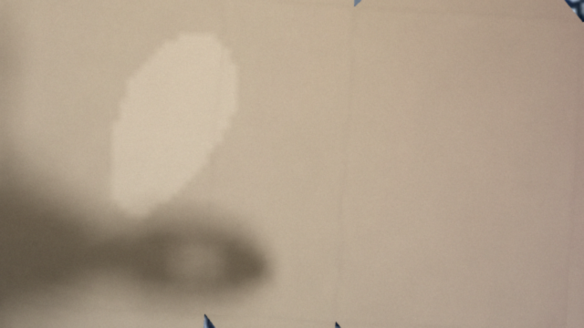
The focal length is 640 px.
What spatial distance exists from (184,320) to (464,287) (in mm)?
154

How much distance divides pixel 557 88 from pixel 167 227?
8.99 inches

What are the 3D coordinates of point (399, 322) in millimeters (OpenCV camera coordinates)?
(59, 87, 349)

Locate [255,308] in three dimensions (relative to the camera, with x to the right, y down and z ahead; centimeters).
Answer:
(-2.0, 7.9, 34.8)

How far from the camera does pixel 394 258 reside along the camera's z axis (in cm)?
35.0

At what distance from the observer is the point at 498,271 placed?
350 millimetres

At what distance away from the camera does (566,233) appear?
35.1 centimetres

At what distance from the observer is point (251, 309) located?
34.8cm

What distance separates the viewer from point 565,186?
35.1 centimetres

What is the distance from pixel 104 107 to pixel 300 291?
0.147m

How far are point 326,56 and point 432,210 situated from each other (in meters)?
0.103

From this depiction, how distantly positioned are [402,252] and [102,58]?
0.196 meters

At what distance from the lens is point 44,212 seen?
0.348m

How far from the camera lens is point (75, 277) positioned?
0.347m

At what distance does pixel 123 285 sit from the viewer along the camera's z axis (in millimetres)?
347

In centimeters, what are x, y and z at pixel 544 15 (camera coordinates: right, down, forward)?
(14.0, -8.3, 35.3)

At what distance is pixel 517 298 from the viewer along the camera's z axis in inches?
13.77

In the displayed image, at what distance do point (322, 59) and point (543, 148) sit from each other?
131 millimetres
